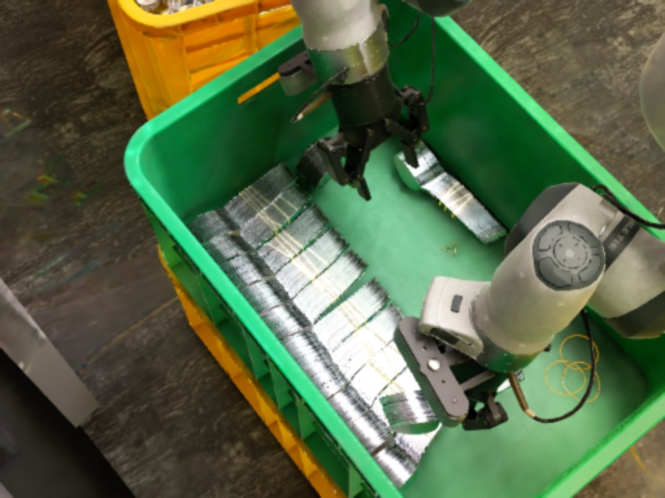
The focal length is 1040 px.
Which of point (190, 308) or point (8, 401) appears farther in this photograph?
point (8, 401)

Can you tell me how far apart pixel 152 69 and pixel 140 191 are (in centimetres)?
32.7

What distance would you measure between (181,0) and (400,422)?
784mm

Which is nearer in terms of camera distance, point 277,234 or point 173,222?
point 173,222

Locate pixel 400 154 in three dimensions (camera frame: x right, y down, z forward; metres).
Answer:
(0.097, -0.133, 1.468)

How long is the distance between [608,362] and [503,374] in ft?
1.15

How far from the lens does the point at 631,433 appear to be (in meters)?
1.09

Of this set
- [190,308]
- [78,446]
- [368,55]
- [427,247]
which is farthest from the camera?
[78,446]

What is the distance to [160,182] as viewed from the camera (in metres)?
1.32

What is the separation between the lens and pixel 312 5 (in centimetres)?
108.4

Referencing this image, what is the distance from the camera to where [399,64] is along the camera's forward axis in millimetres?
1447

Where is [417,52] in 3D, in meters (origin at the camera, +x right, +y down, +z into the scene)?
(0.114, -0.263, 1.386)

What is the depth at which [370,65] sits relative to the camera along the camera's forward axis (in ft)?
3.74

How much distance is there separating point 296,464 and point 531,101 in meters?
0.67

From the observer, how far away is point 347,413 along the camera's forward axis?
1.31m

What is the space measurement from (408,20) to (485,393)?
513mm

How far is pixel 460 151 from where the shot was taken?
4.746ft

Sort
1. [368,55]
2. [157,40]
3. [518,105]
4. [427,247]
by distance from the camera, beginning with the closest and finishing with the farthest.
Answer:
1. [368,55]
2. [518,105]
3. [157,40]
4. [427,247]

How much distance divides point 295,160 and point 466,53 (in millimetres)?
332

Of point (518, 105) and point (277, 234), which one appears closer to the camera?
point (518, 105)

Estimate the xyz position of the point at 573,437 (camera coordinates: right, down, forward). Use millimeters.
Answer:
(312, 244, 1340)

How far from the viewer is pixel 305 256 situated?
1.42 metres

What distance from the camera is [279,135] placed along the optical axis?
56.43 inches
